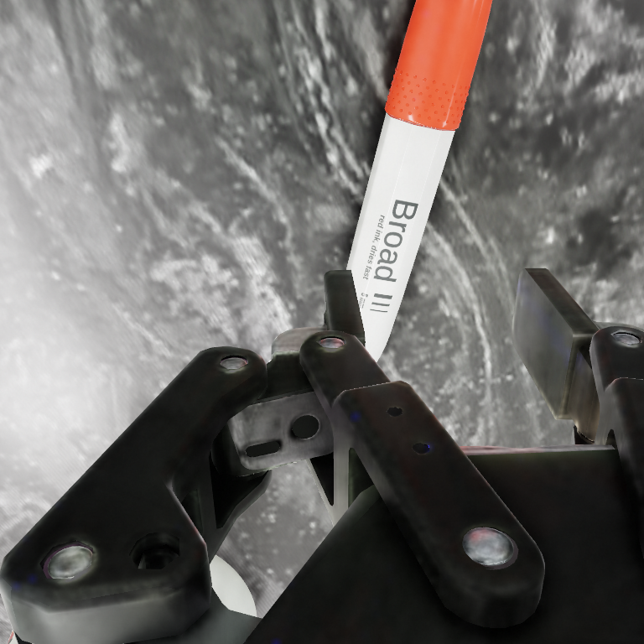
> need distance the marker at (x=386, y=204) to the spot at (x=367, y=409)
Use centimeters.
11.4 centimeters
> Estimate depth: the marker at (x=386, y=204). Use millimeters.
198 millimeters
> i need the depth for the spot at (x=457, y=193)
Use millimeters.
212 millimeters
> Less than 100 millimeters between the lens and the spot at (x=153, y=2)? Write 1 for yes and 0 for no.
0
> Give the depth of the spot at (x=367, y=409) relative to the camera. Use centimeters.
9.6 centimeters
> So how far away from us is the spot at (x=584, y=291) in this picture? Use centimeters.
23.0 centimeters
